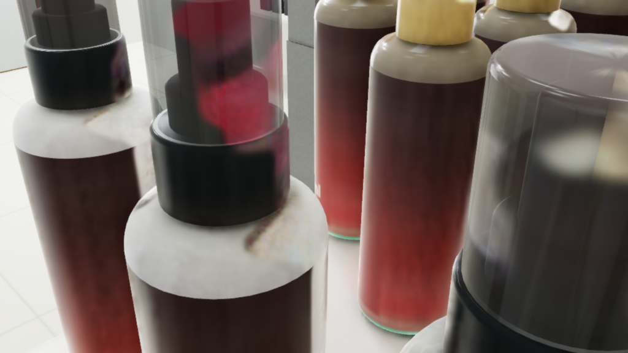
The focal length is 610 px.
What depth does the camera see the point at (144, 185) at?
a. 7.6 in
b. 3.5 in
a
I want the one farther from the camera, the point at (303, 55) or the point at (301, 303).
a. the point at (303, 55)
b. the point at (301, 303)
a
Need depth of the point at (95, 256) from the camera.
a. 7.6 in
b. 4.5 in
a
How far are the point at (144, 185) and the point at (99, 148) from each other?
a. 1.7 in
b. 0.8 in
b
